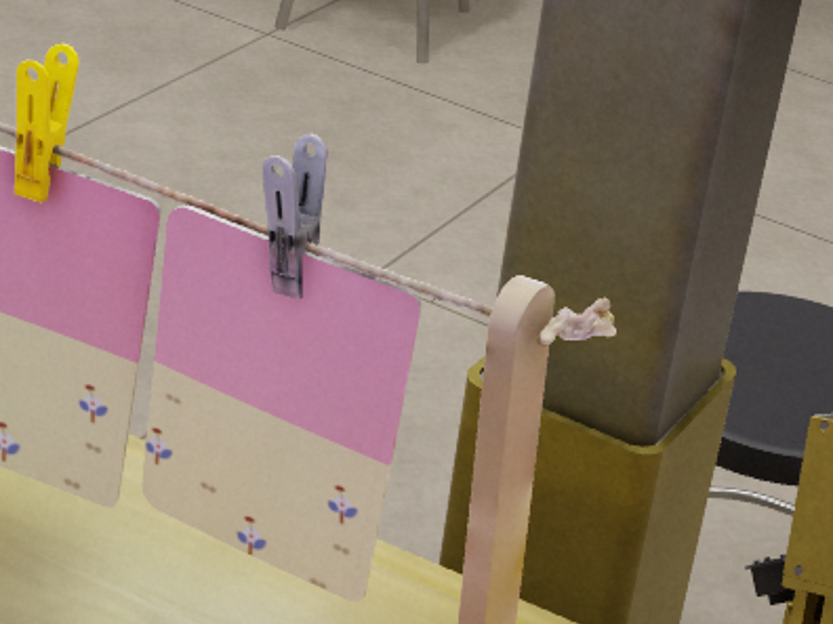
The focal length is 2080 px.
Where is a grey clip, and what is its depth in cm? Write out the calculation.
Pixel: (285, 227)
Endpoints: (283, 293), (297, 141)
Span in pixels = √((297 − 283)² + (293 − 141)²) = 153 px
Real span ≈ 5.3 cm
Depth = focal length × real span / span in pixels = 2080 × 5.3 / 153 = 72.1 cm
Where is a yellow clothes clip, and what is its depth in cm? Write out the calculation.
Pixel: (30, 169)
Endpoints: (24, 197), (51, 48)
Span in pixels = √((51 − 24)² + (197 − 48)²) = 151 px
Real span ≈ 5.4 cm
Depth = focal length × real span / span in pixels = 2080 × 5.4 / 151 = 74.4 cm
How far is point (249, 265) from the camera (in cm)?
72.2
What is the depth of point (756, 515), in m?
2.67
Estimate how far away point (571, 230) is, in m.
1.27
